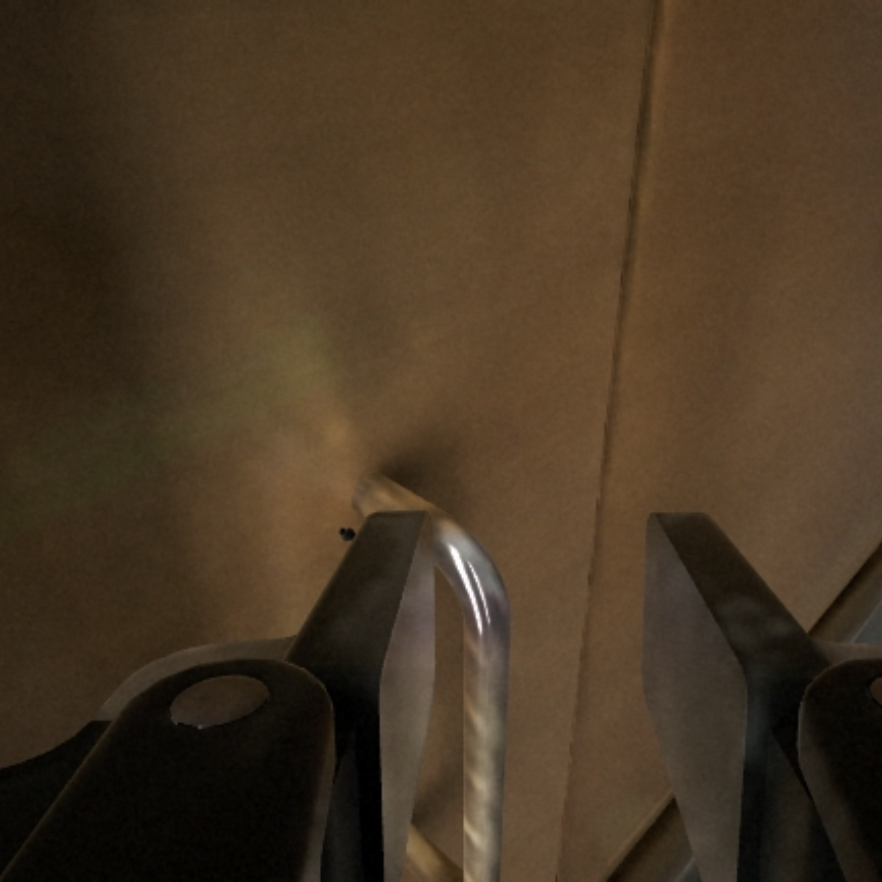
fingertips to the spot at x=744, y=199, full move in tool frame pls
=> 6.1 cm to the right, 5.4 cm up, 14.3 cm forward
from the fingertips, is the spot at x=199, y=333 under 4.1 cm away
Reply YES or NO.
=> NO
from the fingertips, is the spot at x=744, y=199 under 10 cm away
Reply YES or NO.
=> NO
